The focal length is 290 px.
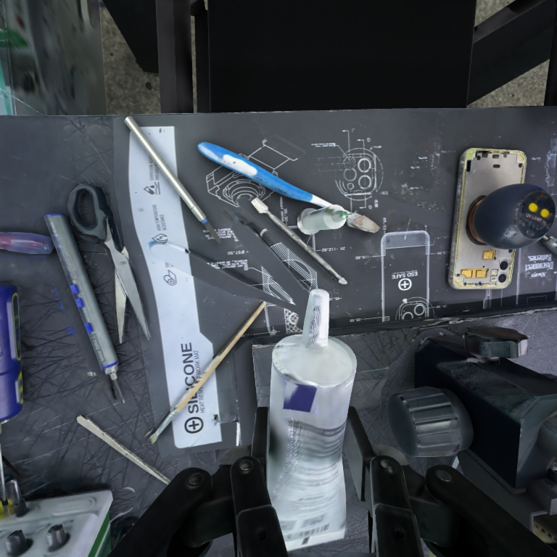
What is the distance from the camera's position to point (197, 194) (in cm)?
28.5

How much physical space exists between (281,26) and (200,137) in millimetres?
429

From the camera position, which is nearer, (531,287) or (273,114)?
(273,114)

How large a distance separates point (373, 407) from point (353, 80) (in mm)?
585

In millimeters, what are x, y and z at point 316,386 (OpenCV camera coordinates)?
(15, 42, 114)

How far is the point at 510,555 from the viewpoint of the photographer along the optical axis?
0.081m

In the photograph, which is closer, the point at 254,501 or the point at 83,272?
the point at 254,501

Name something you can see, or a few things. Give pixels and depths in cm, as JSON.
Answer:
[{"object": "scissors", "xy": [101, 228], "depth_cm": 27.1}, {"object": "dark rounded uv lamp", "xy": [521, 204], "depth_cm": 26.5}]

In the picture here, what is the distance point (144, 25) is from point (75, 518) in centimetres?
92.1

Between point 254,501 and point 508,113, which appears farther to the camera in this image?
point 508,113

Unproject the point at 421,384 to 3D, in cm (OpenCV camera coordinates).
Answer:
(13.9, 10.3, 28.6)

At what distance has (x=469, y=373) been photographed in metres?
0.233

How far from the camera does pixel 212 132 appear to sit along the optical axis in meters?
0.279

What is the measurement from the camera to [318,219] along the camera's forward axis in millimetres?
234

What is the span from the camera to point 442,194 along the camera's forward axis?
1.045 ft

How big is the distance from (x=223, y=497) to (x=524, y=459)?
0.204 meters

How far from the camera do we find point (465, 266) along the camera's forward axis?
32.5 cm

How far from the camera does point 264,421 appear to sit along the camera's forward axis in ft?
0.463
